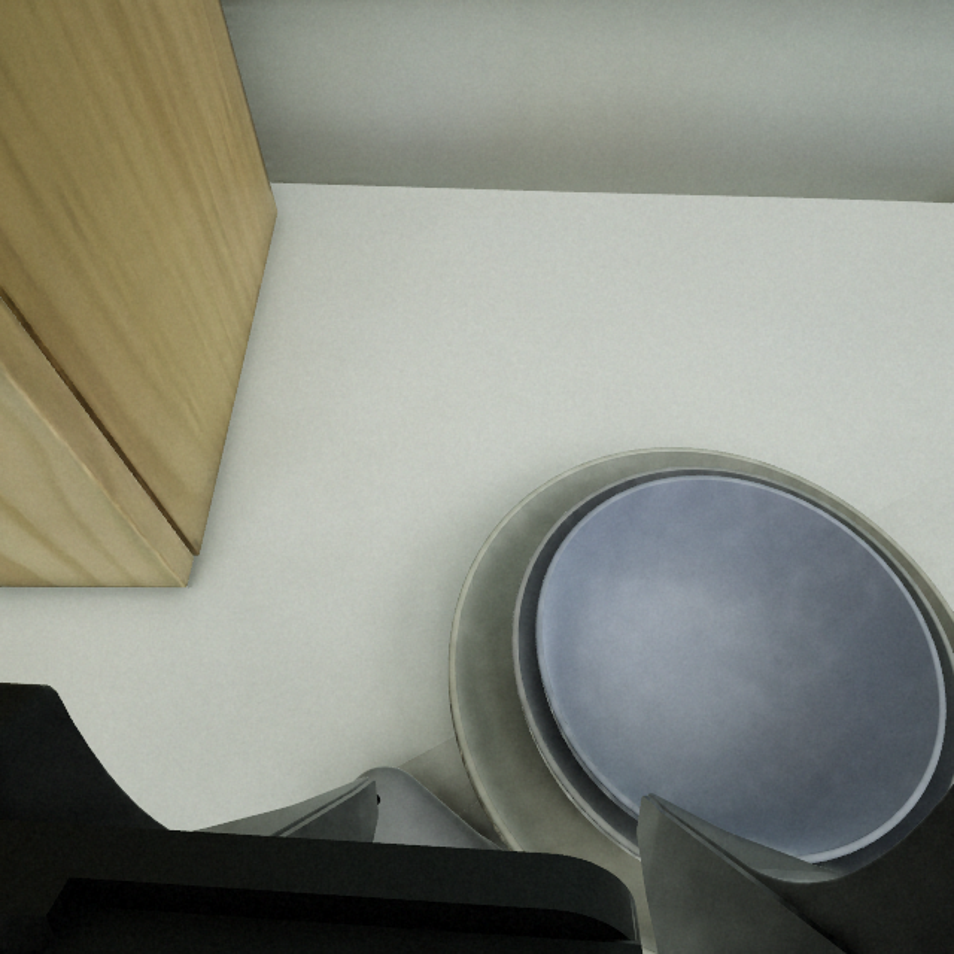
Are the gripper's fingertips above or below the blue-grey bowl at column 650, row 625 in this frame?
below
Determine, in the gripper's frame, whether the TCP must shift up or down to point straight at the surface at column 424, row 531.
down
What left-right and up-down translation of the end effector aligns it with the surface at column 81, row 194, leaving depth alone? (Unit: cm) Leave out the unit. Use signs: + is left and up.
[16, 10]
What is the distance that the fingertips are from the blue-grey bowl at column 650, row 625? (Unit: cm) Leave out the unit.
20
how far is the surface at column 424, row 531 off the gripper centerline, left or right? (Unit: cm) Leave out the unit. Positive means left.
5
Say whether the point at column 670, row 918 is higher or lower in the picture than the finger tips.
lower
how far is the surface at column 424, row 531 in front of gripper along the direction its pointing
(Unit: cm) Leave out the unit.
23
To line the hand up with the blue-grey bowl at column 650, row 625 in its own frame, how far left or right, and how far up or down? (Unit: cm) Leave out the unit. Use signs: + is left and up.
[-6, -9]
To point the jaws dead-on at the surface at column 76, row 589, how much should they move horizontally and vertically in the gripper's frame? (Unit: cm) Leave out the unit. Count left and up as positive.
[23, -9]
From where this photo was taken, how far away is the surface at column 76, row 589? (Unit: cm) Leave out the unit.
37
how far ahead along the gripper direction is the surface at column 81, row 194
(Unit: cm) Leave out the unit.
17
